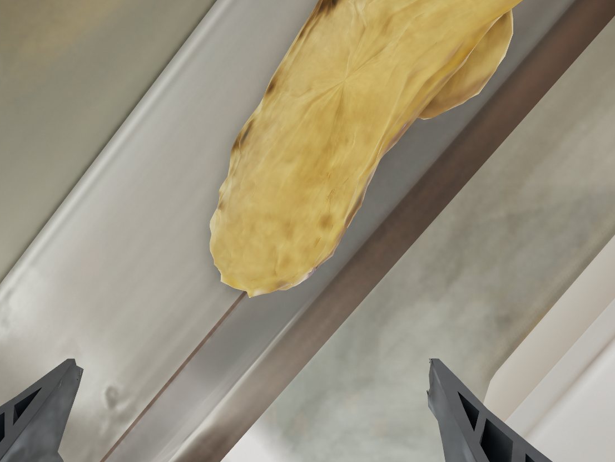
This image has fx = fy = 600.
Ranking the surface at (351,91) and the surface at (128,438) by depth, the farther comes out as the surface at (128,438).
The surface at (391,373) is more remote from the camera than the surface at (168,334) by 223 mm.
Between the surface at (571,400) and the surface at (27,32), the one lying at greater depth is the surface at (27,32).
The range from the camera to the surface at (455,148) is 425 mm.
